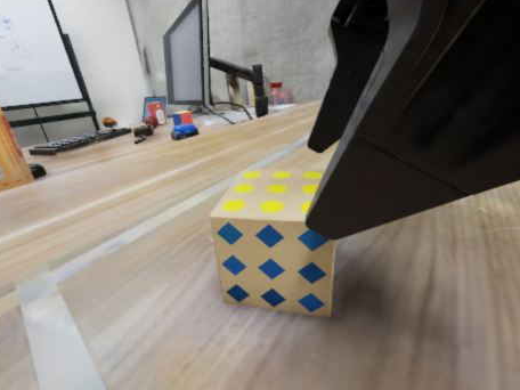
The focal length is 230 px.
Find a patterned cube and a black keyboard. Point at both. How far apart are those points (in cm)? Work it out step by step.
Patterned cube: at (299, 261), depth: about 10.5 cm
Black keyboard: at (53, 146), depth: about 69.1 cm
Difference in the image plane: about 60.7 cm
Depth difference = 69.1 - 10.5 = 58.6 cm
Straight-line distance = sqrt(difference in the image plane^2 + depth difference^2) = sqrt(60.7^2 + 58.6^2) = 84.4 cm
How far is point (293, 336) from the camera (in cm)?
10.8
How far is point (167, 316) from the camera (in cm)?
12.4
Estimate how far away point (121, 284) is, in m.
0.148
